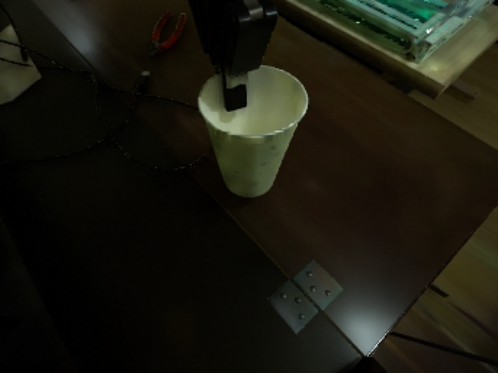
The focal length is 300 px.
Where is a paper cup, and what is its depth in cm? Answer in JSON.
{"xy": [246, 153], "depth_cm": 24.6}
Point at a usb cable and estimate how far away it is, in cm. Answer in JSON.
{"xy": [143, 80], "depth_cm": 46.1}
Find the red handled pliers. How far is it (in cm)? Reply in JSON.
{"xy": [157, 45], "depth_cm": 50.6}
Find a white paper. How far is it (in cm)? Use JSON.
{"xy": [7, 79], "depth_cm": 48.0}
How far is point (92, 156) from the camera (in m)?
0.408
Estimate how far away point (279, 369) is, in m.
0.280
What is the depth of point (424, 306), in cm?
102.6
